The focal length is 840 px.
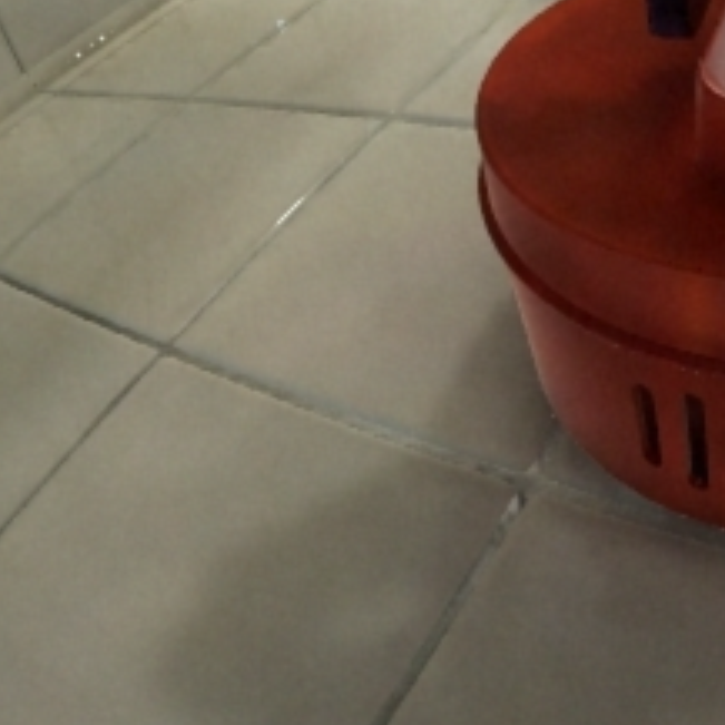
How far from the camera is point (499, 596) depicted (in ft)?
0.470

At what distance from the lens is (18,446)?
8.43 inches

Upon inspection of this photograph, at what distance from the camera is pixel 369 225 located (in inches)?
9.18

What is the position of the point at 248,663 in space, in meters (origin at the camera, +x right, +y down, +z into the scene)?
(-0.022, 0.056, 0.150)

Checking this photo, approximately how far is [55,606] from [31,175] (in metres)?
0.224

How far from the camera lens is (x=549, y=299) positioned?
0.124m

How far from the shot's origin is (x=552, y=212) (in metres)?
0.115

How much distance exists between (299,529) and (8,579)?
73 mm

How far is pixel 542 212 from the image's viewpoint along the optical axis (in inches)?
4.55

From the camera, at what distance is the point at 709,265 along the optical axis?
3.86 inches

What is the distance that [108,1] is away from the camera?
442mm

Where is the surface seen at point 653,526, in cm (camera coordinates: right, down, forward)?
(5.1, 3.0, 14.3)

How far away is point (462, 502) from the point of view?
6.29 inches

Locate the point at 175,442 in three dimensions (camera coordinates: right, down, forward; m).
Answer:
(-0.044, 0.019, 0.197)
